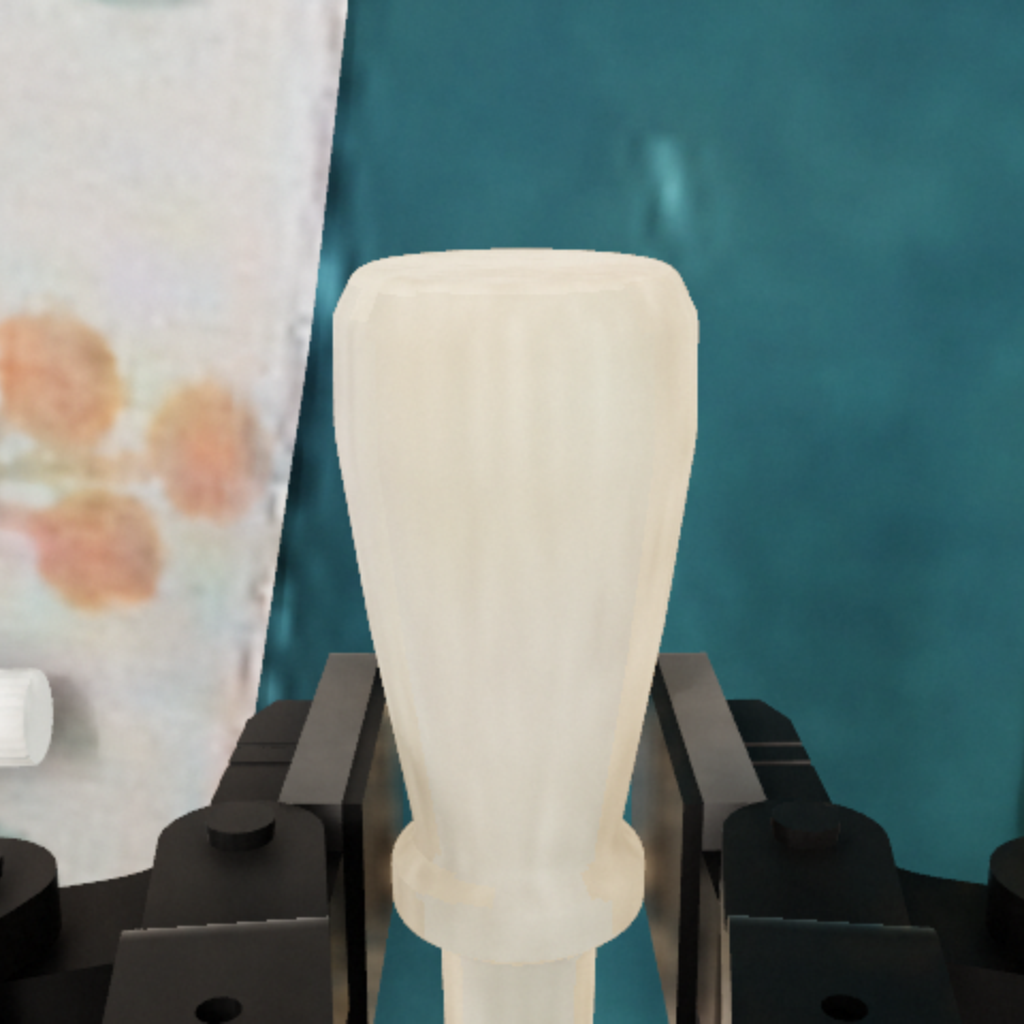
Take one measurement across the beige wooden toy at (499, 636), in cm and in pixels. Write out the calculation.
True size ≈ 2.5 cm
Opposite edges: (371, 636), (660, 636)
Size in pixels = 660 - 371 = 289 px
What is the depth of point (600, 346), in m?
0.12
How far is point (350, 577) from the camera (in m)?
0.24
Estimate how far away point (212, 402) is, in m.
0.23
